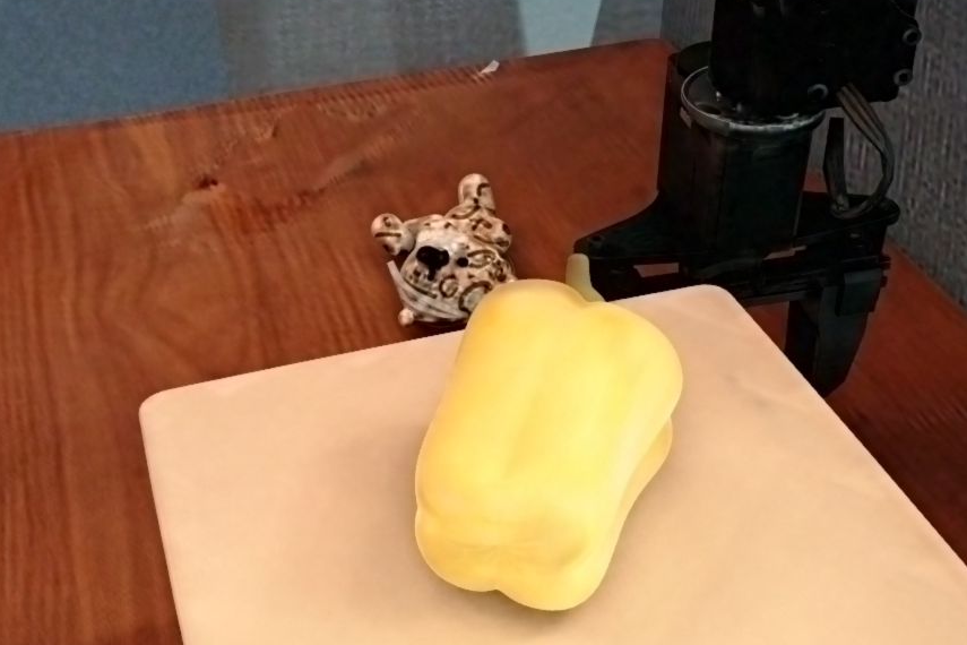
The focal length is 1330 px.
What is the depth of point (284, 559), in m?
0.269
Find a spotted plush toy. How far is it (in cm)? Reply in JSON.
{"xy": [468, 254], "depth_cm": 48.8}
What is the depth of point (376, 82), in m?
0.669
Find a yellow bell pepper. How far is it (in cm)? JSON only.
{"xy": [577, 457], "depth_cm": 23.6}
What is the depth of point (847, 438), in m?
0.295
